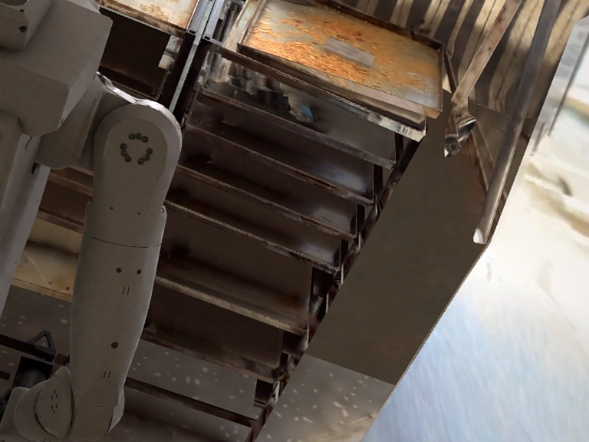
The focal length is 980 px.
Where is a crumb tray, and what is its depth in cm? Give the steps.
Location: (392, 72)
Edges: (250, 16), (442, 80)
Size in pixels = √((442 − 250)² + (80 − 16)²) = 202 px
True size ≈ 47.0 cm
Depth = focal length × true size ÷ size in pixels = 980 × 47.0 ÷ 202 = 228.0 cm
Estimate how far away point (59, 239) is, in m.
2.372
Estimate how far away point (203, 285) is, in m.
2.414
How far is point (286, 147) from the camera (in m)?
2.270
